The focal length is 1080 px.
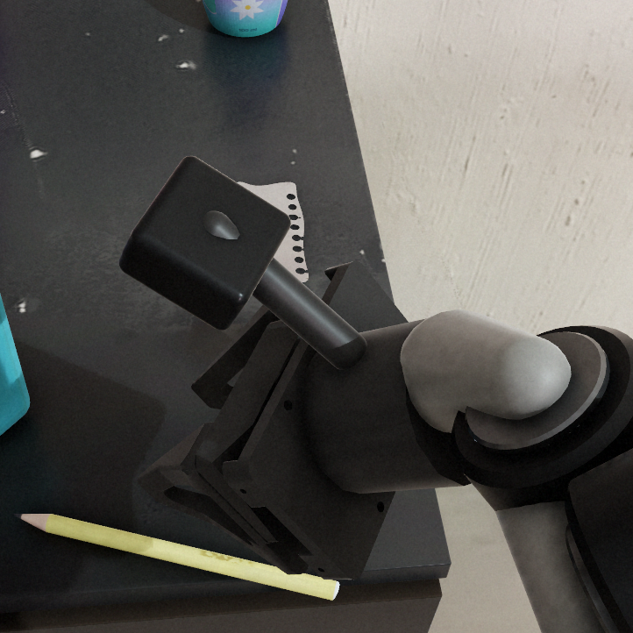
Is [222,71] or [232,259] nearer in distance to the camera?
[232,259]

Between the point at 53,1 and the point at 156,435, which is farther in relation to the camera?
the point at 53,1

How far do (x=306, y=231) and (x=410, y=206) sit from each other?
46.5cm

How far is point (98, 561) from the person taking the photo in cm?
50.6

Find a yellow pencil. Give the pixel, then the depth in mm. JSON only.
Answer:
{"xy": [201, 556], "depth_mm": 501}

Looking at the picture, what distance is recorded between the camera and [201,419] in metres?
0.560

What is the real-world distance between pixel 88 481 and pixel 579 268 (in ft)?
2.627

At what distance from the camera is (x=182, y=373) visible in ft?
1.898

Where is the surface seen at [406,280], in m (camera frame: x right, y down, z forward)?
(0.098, -0.040, 1.189)

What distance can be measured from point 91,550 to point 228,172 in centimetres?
27.0

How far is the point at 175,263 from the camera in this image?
1.080 ft

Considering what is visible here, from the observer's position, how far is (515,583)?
1.390 meters

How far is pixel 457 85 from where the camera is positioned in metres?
0.987

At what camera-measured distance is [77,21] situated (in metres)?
0.773

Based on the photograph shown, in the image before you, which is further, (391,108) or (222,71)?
(391,108)

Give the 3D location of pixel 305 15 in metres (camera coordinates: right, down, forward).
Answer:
(-0.008, -0.218, 0.787)

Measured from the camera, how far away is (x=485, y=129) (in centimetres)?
103.3

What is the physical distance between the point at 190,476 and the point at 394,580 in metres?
0.189
